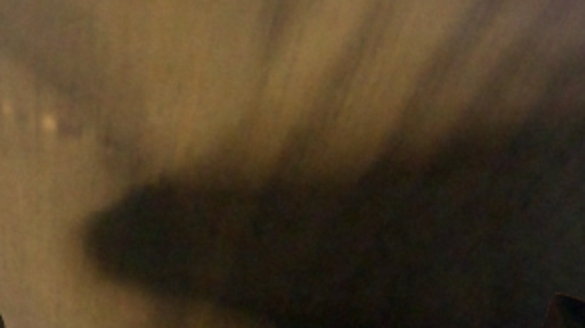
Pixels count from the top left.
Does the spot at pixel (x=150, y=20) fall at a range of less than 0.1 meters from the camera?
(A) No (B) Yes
(B) Yes

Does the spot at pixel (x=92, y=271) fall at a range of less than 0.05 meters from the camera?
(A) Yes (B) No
(B) No

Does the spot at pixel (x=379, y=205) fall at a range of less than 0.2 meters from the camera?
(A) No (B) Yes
(B) Yes

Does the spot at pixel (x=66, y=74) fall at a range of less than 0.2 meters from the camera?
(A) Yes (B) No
(A) Yes

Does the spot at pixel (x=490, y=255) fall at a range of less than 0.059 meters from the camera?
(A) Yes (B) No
(B) No

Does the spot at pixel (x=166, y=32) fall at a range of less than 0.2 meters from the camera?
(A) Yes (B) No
(A) Yes

